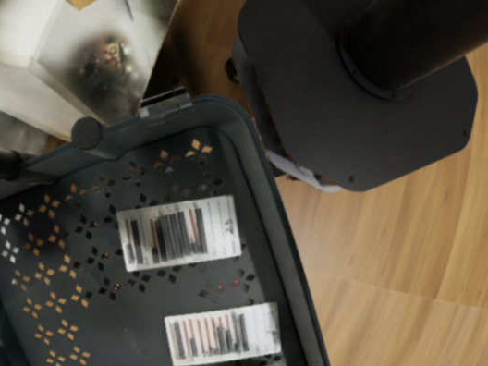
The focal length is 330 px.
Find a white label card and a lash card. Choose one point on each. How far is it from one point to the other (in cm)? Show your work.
White label card: pixel (173, 241), depth: about 26.6 cm
Lash card: pixel (195, 346), depth: about 26.7 cm
Difference in the image plane: about 9.7 cm
Depth difference = 26.7 - 26.6 = 0.1 cm
Distance = sqrt(difference in the image plane^2 + depth difference^2) = sqrt(9.7^2 + 0.1^2) = 9.7 cm
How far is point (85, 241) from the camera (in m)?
0.270
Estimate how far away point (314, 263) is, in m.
0.926
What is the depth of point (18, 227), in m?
0.270
